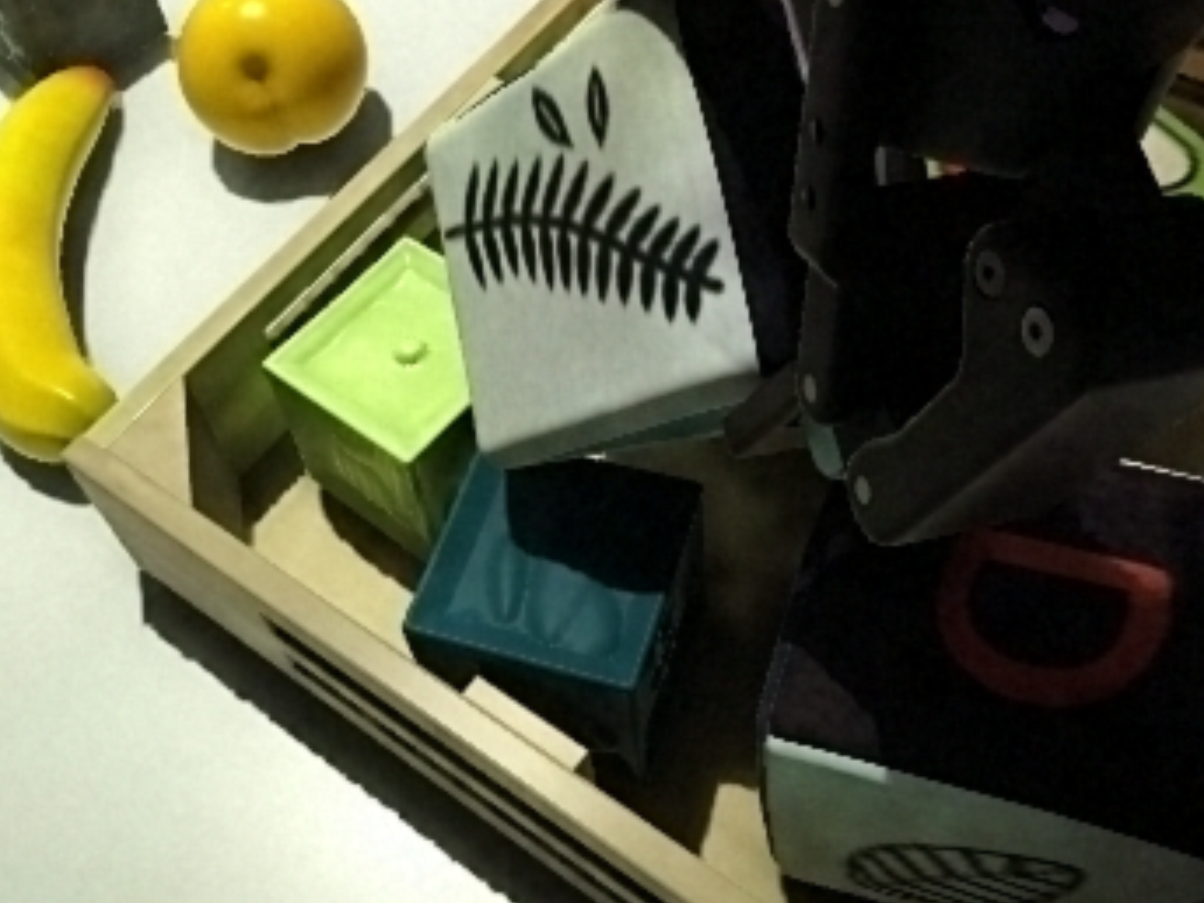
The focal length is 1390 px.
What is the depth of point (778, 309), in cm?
24.8
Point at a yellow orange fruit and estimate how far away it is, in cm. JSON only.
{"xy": [243, 75], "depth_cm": 43.5}
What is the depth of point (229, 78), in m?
0.434
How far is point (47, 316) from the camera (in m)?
0.407
